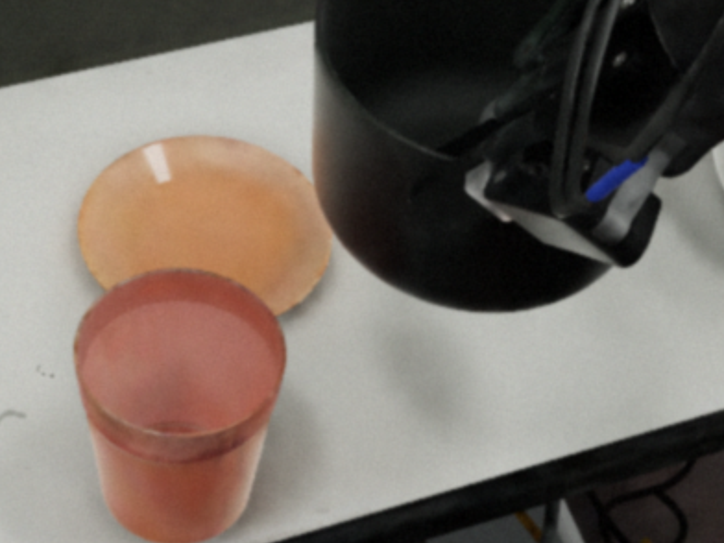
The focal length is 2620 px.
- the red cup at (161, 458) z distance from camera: 915 mm
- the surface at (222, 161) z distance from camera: 1087 mm
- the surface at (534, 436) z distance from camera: 1016 mm
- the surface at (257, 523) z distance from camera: 981 mm
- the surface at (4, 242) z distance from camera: 1059 mm
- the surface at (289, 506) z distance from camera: 987 mm
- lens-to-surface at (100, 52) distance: 1118 mm
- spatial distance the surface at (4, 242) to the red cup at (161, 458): 180 mm
